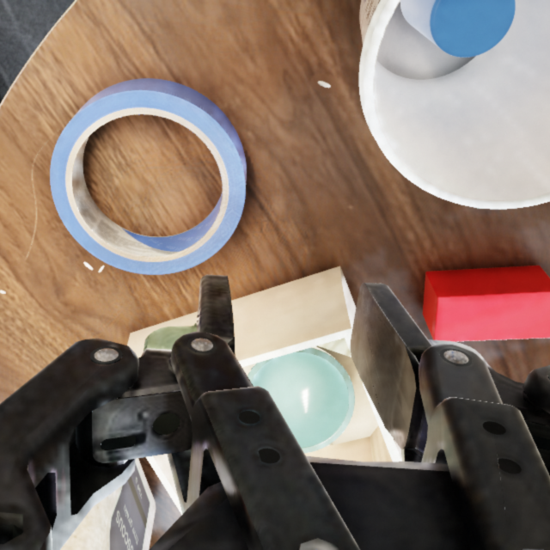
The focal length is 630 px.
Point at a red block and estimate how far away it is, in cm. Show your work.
Location: (530, 296)
Opposite edges: (490, 268), (493, 340)
Size in pixels = sqrt((493 - 490)^2 + (340 - 268)^2) = 72 px
Physical size: about 3.9 cm
Depth = focal length * physical size / size in pixels = 630 * 3.9 / 72 = 34.1 cm
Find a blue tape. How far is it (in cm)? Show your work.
Location: (229, 209)
Opposite edges: (49, 176), (246, 176)
Size in pixels = 246 - 49 = 197 px
Physical size: about 9.8 cm
Depth = focal length * physical size / size in pixels = 630 * 9.8 / 197 = 31.3 cm
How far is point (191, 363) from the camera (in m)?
0.117
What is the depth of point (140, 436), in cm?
12.0
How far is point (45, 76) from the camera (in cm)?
31.6
